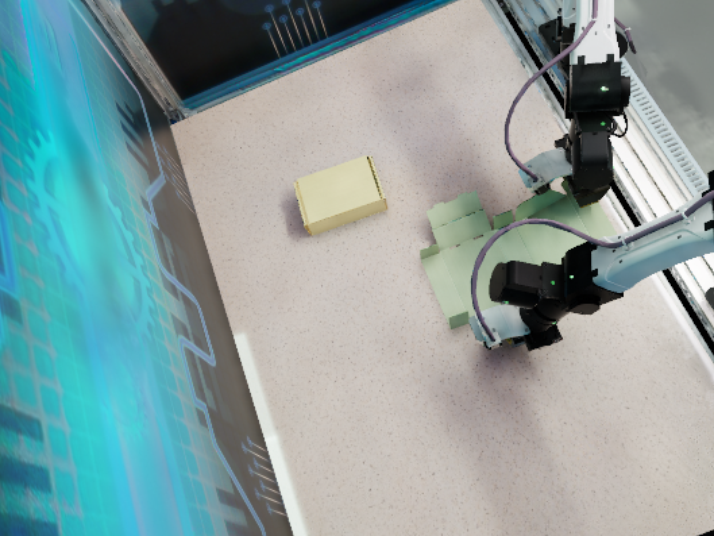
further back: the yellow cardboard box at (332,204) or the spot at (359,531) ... yellow cardboard box at (332,204)
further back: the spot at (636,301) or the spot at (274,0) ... spot at (274,0)
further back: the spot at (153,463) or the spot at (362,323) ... spot at (362,323)
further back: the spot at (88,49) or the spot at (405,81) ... spot at (405,81)
